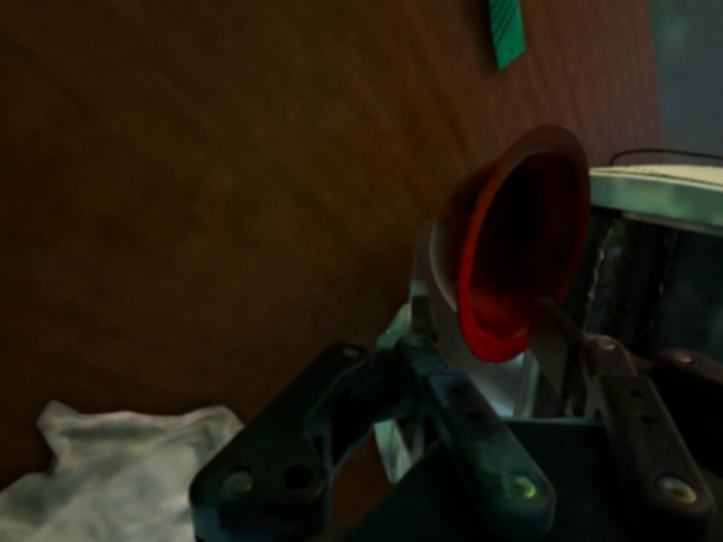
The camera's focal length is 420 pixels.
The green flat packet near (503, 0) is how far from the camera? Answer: From the viewpoint of this photo, the green flat packet near (503, 0) is 271 millimetres away.
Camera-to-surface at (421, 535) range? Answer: The distance between the lens and the surface at (421, 535) is 66 millimetres.
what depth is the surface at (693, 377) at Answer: From the viewpoint of this photo, the surface at (693, 377) is 101 millimetres away.
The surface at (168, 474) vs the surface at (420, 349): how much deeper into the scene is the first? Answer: Relative to the camera, the surface at (168, 474) is deeper than the surface at (420, 349) by 103 millimetres.
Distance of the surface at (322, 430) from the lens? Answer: The camera depth at the surface at (322, 430) is 97 millimetres.
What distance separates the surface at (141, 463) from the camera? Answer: From the lens, the surface at (141, 463) is about 211 millimetres away.
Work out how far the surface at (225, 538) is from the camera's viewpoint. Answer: From the lens, the surface at (225, 538) is about 72 millimetres away.
